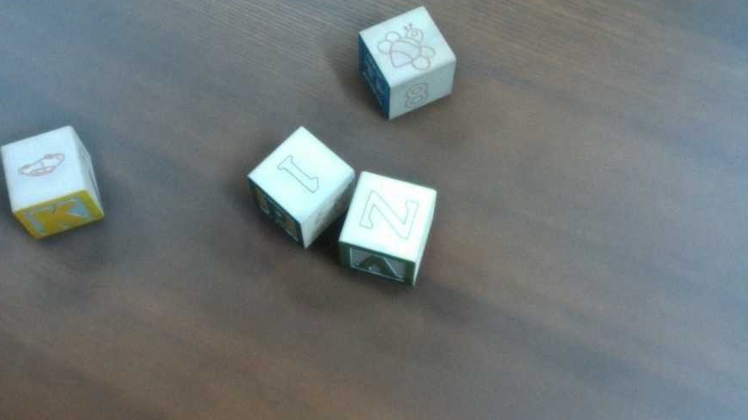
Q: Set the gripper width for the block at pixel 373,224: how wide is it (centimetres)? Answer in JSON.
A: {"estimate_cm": 3.1}
